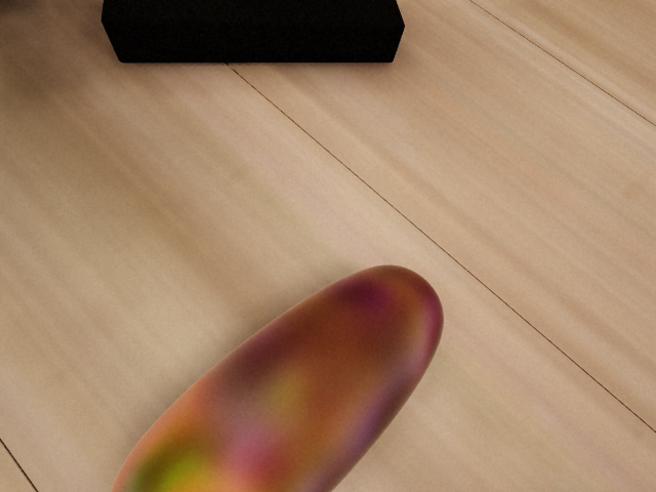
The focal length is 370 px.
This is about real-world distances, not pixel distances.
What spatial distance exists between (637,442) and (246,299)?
0.498 feet

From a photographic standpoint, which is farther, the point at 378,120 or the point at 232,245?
the point at 378,120

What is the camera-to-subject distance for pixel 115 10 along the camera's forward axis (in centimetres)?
15.5

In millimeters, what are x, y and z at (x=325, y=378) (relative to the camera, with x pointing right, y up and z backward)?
(-1, -31, -85)

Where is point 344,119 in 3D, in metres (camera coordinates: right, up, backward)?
(0.008, 0.061, -0.177)

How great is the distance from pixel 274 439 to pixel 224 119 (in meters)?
0.139

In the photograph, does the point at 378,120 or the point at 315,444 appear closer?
the point at 315,444

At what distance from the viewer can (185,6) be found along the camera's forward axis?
0.162 meters

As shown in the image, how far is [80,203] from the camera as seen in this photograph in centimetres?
14.2

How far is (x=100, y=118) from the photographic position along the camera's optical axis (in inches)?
6.27

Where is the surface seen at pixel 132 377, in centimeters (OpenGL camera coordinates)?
(-6.4, -4.3, -12.0)

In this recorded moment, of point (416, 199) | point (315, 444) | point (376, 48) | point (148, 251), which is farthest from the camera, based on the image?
point (376, 48)

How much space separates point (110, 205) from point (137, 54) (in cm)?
7.7

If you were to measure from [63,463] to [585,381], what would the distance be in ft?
0.593

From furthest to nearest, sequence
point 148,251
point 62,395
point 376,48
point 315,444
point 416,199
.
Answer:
point 376,48 → point 416,199 → point 148,251 → point 62,395 → point 315,444

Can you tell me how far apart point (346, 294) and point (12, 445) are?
11.0cm

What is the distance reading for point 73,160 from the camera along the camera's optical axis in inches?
5.88

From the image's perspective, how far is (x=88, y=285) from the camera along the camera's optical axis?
0.428ft

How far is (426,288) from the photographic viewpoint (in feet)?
0.349

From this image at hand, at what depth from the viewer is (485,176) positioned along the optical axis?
0.174 m

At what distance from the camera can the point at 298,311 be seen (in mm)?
103

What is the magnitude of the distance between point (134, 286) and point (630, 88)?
283 mm

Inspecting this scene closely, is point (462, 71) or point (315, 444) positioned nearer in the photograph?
point (315, 444)
